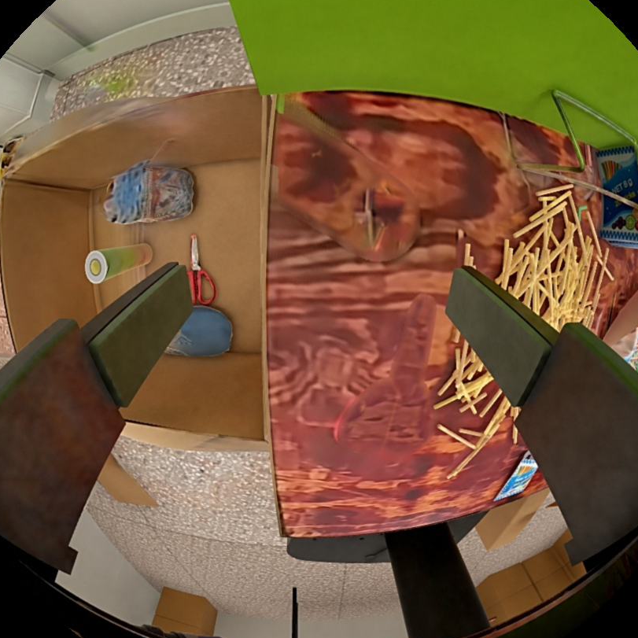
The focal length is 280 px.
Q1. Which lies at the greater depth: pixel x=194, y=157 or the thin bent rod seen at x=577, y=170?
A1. Of pixel x=194, y=157 and the thin bent rod seen at x=577, y=170, the more distant from the viewpoint is pixel x=194, y=157.

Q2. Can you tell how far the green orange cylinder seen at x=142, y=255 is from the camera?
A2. Measured from the camera, the green orange cylinder seen at x=142, y=255 is 0.507 meters away.

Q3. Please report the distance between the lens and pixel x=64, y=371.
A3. Relative to the camera, pixel x=64, y=371 sits at a depth of 0.036 meters.

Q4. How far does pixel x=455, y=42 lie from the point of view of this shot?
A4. In this image, the depth of pixel x=455, y=42 is roughly 0.090 meters.

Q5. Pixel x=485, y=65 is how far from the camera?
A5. Looking through the camera, pixel x=485, y=65 is about 0.106 meters away.

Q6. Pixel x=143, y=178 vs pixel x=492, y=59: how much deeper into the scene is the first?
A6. The additional distance from the camera to pixel x=143, y=178, beyond pixel x=492, y=59, is 0.349 meters.

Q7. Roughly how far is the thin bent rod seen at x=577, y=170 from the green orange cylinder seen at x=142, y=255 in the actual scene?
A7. The actual distance between the thin bent rod seen at x=577, y=170 and the green orange cylinder seen at x=142, y=255 is close to 0.690 meters.

